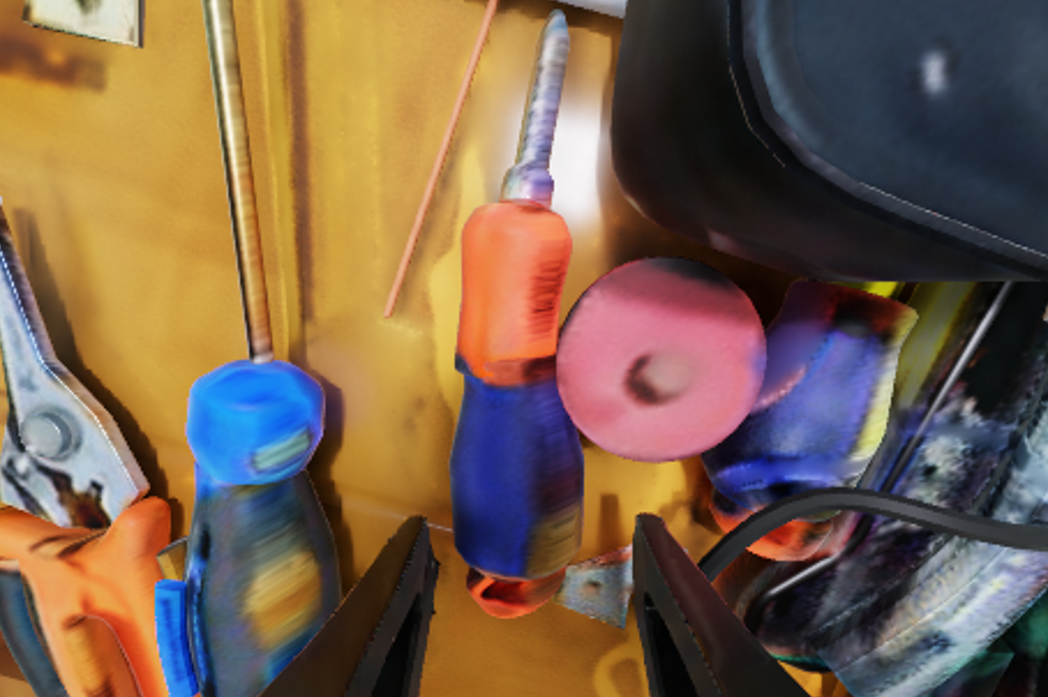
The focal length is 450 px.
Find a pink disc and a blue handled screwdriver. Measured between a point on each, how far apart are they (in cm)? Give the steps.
Pink disc: pixel (686, 347), depth ≈ 9.4 cm
Blue handled screwdriver: pixel (278, 548), depth ≈ 10.2 cm
Gap in the image plane ≈ 9.9 cm
Depth gap = 10.2 - 9.4 = 0.8 cm
Total distance = √(gap in the image plane² + depth gap²) = √(9.9² + 0.8²) = 9.9 cm
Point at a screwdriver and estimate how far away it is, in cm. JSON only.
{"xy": [508, 499], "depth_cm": 9.5}
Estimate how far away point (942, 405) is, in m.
0.099
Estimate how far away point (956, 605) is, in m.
0.095
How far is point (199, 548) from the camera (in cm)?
9.9
